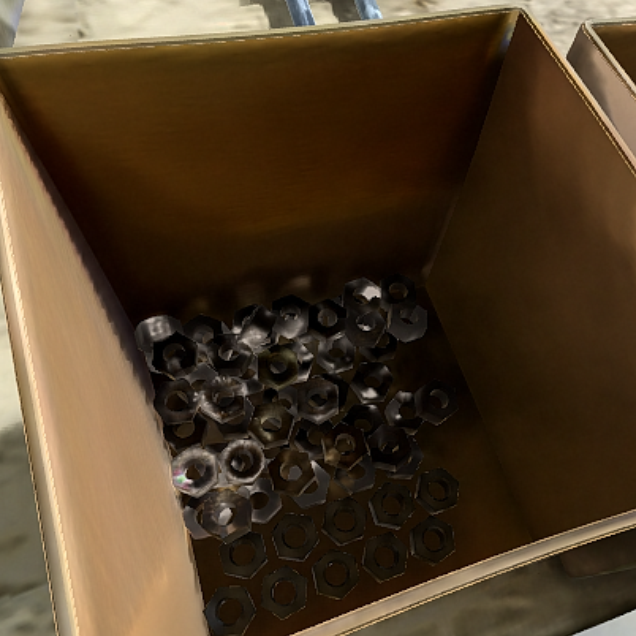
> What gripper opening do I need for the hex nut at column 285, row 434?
roughly 15 millimeters
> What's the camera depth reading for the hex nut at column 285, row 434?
roughly 176 millimeters
